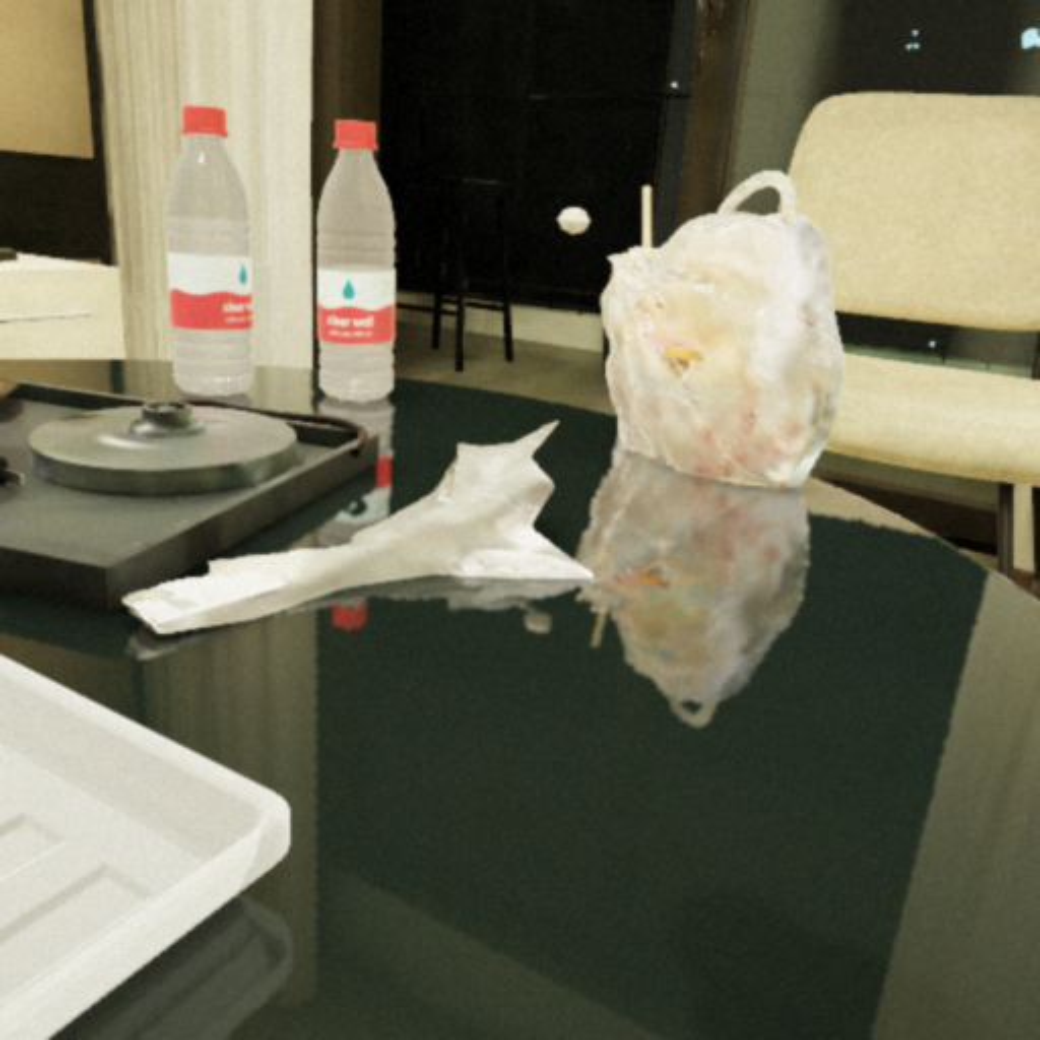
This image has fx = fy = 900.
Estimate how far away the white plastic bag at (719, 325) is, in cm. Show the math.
True size ≈ 16.8 cm
Edge pixels: (705, 215), (740, 483)
Apparent size = √((740 − 705)² + (483 − 215)²) = 270 px
Distance = focal length × true size / apparent size = 900 × 16.8 / 270 = 56.0 cm
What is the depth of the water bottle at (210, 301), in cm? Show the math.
True size ≈ 19.0 cm
Edge pixels: (205, 134), (213, 395)
Apparent size = √((213 − 205)² + (395 − 134)²) = 261 px
Distance = focal length × true size / apparent size = 900 × 19.0 / 261 = 65.5 cm
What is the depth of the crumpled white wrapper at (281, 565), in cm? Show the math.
True size ≈ 19.1 cm
Edge pixels: (124, 601), (542, 506)
Apparent size = √((542 − 124)² + (601 − 506)²) = 429 px
Distance = focal length × true size / apparent size = 900 × 19.1 / 429 = 40.1 cm
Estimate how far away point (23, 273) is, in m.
1.620
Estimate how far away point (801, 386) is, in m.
0.541
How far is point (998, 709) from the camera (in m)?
0.325
